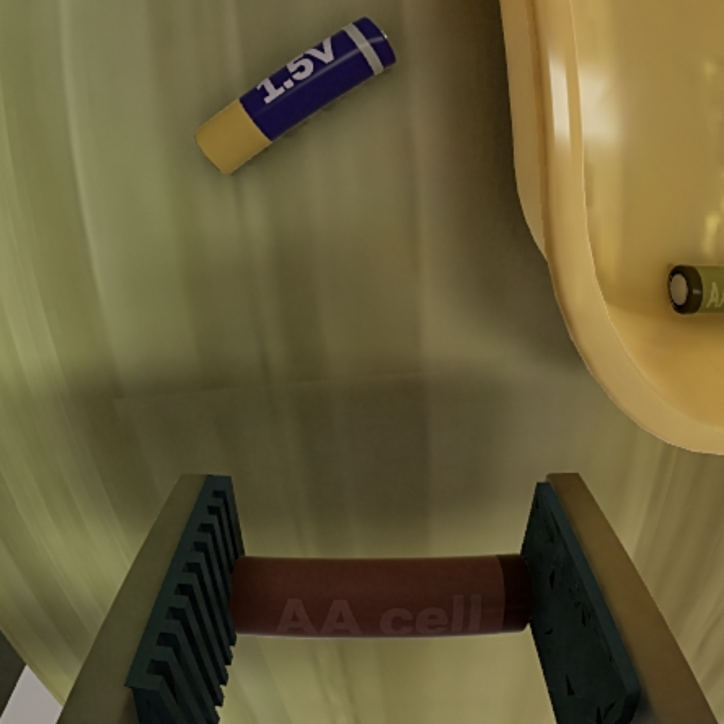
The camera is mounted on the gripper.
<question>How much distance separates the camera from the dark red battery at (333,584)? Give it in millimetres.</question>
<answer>76 millimetres</answer>
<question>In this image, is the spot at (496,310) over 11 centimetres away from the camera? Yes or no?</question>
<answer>yes</answer>
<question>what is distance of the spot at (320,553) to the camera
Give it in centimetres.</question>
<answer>17.4 centimetres</answer>
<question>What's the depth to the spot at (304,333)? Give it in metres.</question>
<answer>0.143 metres</answer>
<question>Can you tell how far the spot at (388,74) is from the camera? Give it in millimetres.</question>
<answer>116 millimetres</answer>
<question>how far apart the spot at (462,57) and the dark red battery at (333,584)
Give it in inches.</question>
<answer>4.8 inches</answer>
